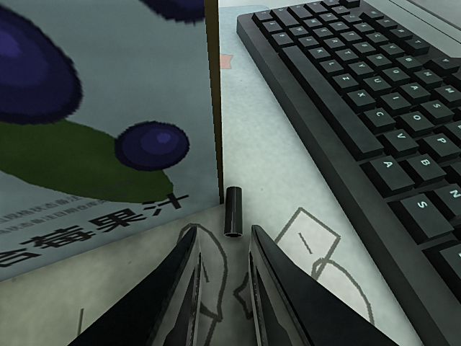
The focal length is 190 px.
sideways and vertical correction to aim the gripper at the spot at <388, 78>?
Right by 0.122 meters, then up by 0.070 meters
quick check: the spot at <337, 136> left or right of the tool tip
Right
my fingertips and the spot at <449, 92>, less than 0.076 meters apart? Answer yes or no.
No
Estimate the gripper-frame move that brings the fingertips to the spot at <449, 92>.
Right by 0.153 meters, then up by 0.061 meters, then forward by 0.061 meters
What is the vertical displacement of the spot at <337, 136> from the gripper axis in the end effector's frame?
Up by 0.037 meters
